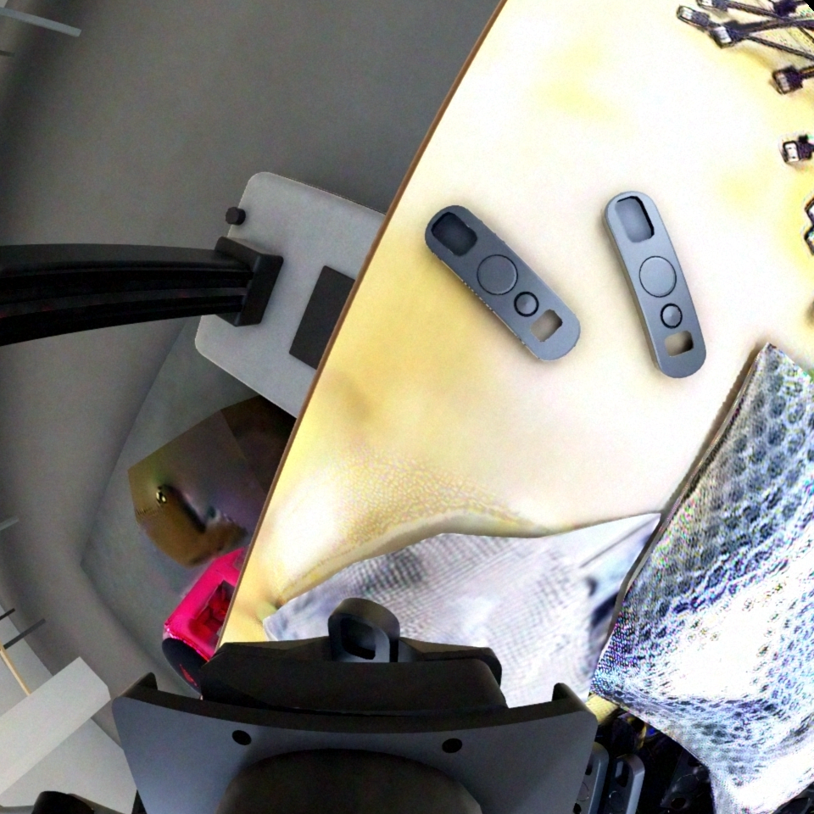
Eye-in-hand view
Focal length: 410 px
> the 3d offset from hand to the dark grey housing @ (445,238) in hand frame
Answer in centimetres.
Right: 3.9 centimeters, up: 18.9 centimeters, forward: 0.9 centimeters.
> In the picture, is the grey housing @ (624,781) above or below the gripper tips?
Below.
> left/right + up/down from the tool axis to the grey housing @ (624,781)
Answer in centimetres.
Right: 18.3 centimeters, down: 15.9 centimeters.
